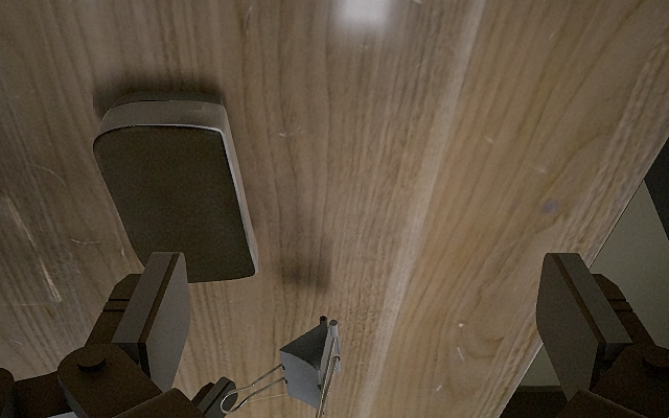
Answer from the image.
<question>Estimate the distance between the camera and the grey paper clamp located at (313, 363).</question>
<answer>about 16.1 inches</answer>
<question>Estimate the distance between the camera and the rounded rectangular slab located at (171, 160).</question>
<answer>about 12.2 inches</answer>
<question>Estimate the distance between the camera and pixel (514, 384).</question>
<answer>about 21.2 inches</answer>
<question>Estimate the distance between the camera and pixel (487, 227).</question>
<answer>about 15.5 inches</answer>
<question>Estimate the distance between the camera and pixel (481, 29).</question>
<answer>about 11.6 inches</answer>
